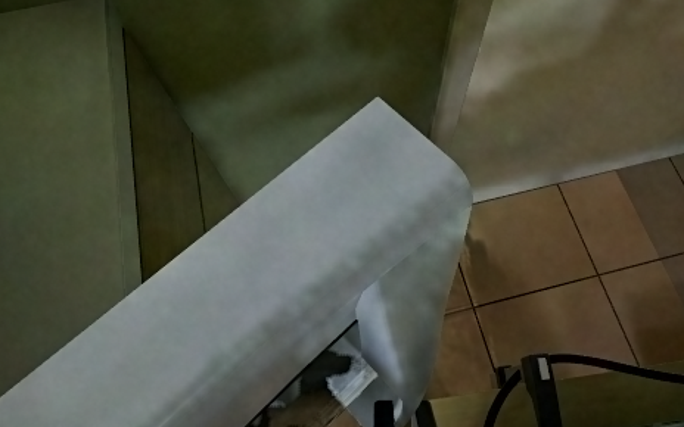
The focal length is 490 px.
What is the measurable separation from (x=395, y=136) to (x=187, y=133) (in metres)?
0.689

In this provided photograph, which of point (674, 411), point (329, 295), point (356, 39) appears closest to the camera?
point (329, 295)

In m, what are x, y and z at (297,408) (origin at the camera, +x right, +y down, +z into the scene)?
(-0.011, 0.047, 0.118)

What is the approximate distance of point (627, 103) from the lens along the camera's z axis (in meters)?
1.031

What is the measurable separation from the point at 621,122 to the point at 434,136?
53.2cm

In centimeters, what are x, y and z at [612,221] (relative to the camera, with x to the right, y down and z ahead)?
(77.4, 2.4, 134.4)

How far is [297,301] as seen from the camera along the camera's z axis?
68 millimetres

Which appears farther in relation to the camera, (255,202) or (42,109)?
(42,109)

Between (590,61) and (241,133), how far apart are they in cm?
62.8

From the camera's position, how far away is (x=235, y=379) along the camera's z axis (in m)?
0.068

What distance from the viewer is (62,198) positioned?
424 mm

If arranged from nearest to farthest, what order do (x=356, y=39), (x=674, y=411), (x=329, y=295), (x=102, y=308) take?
(x=329, y=295) < (x=102, y=308) < (x=674, y=411) < (x=356, y=39)

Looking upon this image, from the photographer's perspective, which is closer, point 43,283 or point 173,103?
point 43,283

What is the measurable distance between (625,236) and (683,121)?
0.336 m

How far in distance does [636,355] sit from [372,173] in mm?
1408

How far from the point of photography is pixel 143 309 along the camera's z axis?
6.9 cm

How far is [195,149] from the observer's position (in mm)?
739

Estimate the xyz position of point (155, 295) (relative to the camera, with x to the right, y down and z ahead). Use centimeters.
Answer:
(-2.6, 1.1, 7.0)

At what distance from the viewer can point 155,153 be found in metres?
0.549

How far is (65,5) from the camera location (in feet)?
1.669

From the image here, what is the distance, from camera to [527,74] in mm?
841

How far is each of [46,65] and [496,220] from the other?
115.9cm
